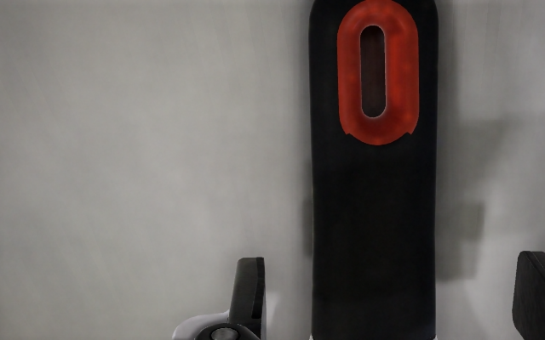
Q1. how far r the fingers from pixel column 250, row 165
Use a full sentence.
A1. Distance from the claw tips to pixel column 250, row 165 is estimated at 51 mm.

Q2. In which lateral direction, left or right, does pixel column 540, row 200 sit relative to the gripper? Use a full sentence.
A2. To center on pixel column 540, row 200, the arm must translate right.

Q3. Lateral shift needed to align the end effector with pixel column 38, row 44? Use a full sentence.
A3. The lateral shift required before the jaws line up with pixel column 38, row 44 is 98 mm to the left.

Q4. Looking down the gripper's axis, how far ahead of the tips is pixel column 540, row 200? Use a full sentence.
A4. The gripper's remaining advance to be level with pixel column 540, row 200 is 23 mm.

Q5. Guess how far pixel column 38, row 44 is from the lens. Use a full sentence.
A5. From the viewpoint of this photo, pixel column 38, row 44 is 174 mm away.

Q6. For alignment with pixel column 540, row 200, how much vertical motion in the tool frame does the gripper need? Use a full sentence.
A6. Seen from the wrist camera, pixel column 540, row 200 sits off the gripper axis vertically, at 14 mm up.

